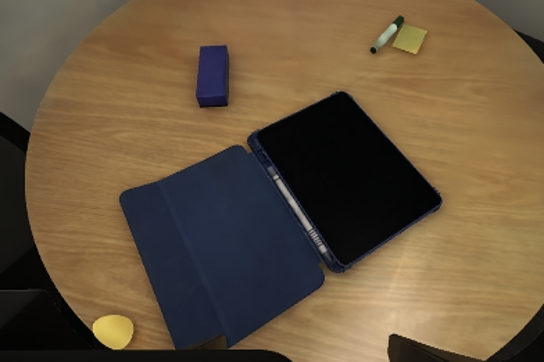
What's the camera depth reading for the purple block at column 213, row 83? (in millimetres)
562 millimeters.

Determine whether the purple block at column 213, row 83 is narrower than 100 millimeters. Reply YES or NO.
YES.

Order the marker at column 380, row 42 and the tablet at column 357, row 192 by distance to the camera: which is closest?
The tablet.

